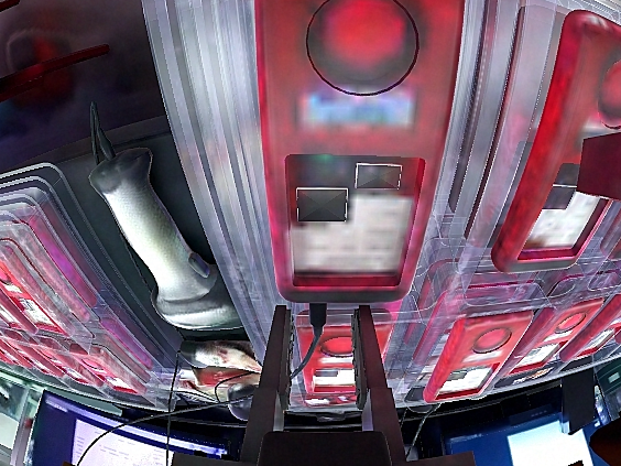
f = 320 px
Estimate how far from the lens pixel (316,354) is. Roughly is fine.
around 17 cm

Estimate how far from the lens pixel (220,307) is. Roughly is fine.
around 21 cm

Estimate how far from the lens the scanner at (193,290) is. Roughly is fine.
around 21 cm

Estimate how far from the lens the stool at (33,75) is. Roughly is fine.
around 48 cm

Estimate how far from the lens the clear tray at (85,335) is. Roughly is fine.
around 21 cm

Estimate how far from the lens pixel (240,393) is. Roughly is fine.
around 39 cm

